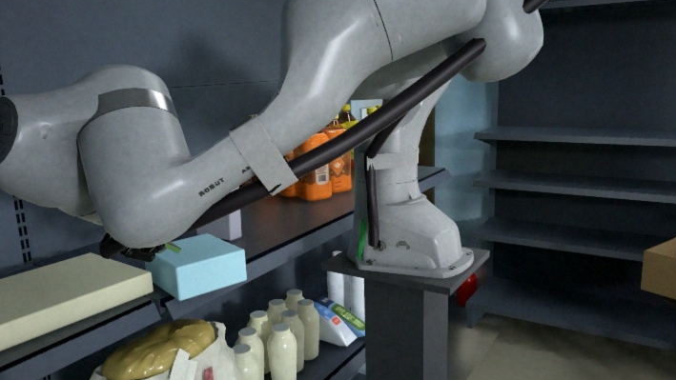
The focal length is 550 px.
Input: Range to the cream-coloured bottle near (285, 373)?
Output: ~1229mm
Input: Range to point (189, 199)?
Output: ~476mm
Input: Range to point (201, 128)?
Output: ~1363mm
Input: Range to point (296, 201)?
Output: ~1430mm
Input: Range to point (413, 71)?
Output: ~807mm
Input: Range to point (408, 379)?
Output: ~955mm
Input: Looking at this photo, what's the depth of point (325, 69)?
Output: ~475mm
